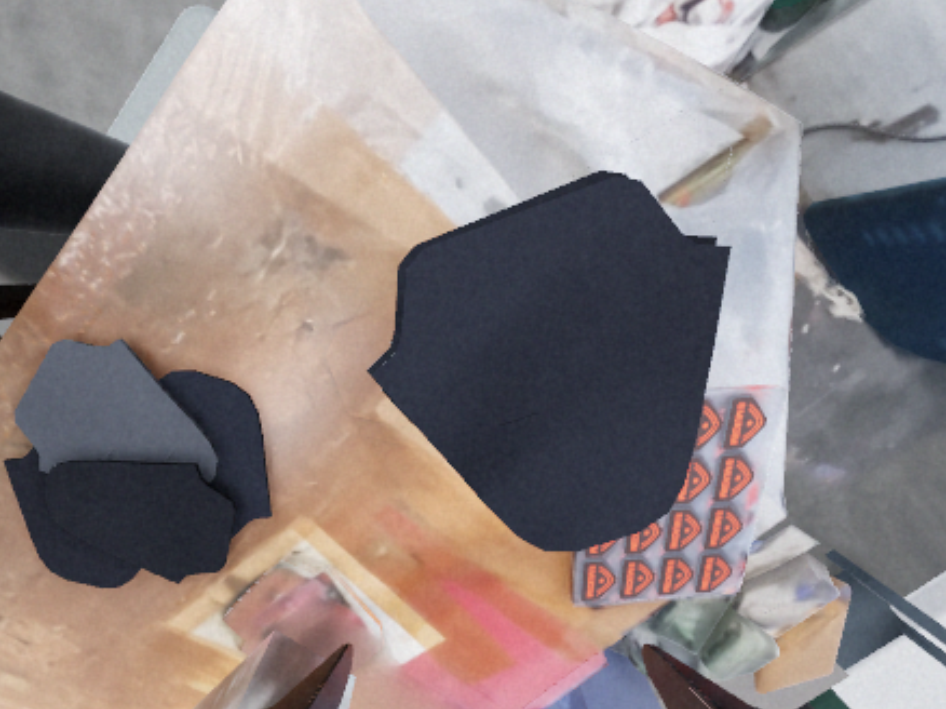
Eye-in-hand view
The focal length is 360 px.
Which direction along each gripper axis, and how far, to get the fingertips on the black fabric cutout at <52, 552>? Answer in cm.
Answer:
left 30.8cm, down 3.9cm, forward 15.7cm
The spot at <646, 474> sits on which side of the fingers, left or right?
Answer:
right
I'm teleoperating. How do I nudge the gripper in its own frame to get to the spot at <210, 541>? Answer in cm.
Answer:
left 19.1cm, down 3.0cm, forward 15.3cm
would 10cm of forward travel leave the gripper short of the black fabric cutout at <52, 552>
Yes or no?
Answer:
yes
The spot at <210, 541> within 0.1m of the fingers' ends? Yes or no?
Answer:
no
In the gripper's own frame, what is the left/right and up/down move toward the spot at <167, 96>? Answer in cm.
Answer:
left 16.4cm, up 23.1cm
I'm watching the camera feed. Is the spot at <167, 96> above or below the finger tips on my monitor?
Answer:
above
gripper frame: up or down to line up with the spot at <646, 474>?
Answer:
up
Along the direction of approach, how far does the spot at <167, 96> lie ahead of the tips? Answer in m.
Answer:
0.072m
